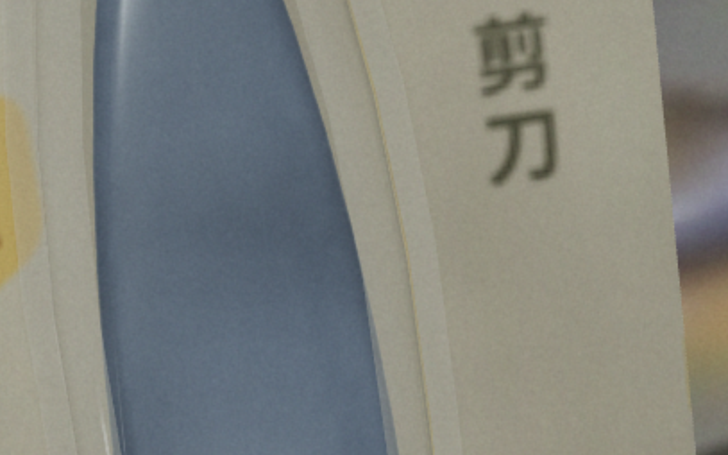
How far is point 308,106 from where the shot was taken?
0.141m

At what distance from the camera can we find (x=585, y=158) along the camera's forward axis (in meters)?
0.151

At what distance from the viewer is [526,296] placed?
153 millimetres

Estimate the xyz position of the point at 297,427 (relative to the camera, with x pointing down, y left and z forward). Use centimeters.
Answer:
(2.0, 0.7, 14.5)

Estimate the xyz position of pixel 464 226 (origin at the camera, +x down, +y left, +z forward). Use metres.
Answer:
(0.000, -0.011, 0.151)

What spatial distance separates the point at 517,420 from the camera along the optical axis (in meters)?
0.154

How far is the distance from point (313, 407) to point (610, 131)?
0.139 feet

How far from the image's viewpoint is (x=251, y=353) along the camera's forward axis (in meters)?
0.143

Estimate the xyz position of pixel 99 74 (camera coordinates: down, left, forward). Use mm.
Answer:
(-15, 26, 139)

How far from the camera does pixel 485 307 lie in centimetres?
15.2

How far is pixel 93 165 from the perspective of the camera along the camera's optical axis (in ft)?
0.462

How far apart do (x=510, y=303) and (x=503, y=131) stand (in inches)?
0.72

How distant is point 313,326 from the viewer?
0.144 m

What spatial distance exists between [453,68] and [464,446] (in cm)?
4.1

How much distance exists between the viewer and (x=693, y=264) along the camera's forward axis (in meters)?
0.173

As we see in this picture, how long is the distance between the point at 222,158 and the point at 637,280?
47mm
